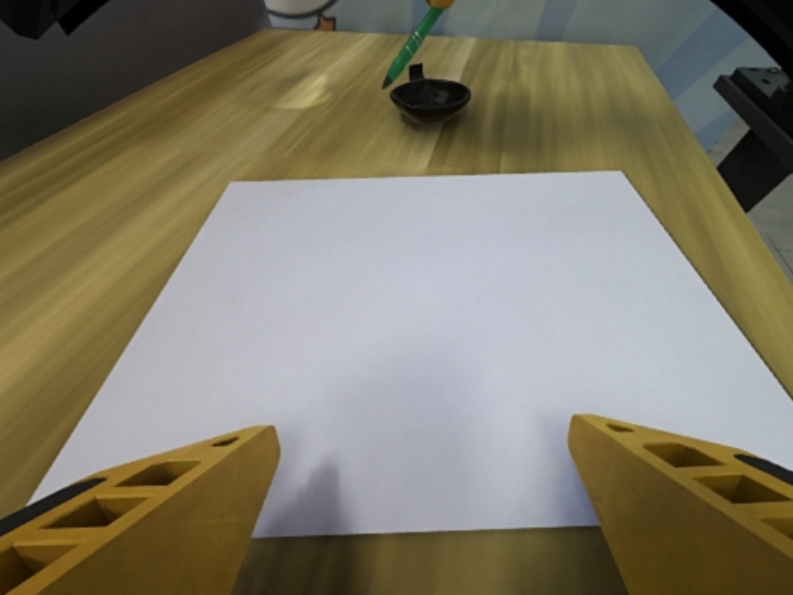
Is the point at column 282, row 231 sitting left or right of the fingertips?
left
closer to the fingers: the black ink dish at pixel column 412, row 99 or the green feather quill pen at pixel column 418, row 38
green feather quill pen
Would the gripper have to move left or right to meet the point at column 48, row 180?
left
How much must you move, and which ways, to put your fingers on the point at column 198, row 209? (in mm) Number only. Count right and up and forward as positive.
(-161, 62, 147)
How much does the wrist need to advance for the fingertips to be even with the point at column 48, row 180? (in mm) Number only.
183
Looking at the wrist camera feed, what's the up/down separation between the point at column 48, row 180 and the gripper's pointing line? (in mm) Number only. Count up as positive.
83
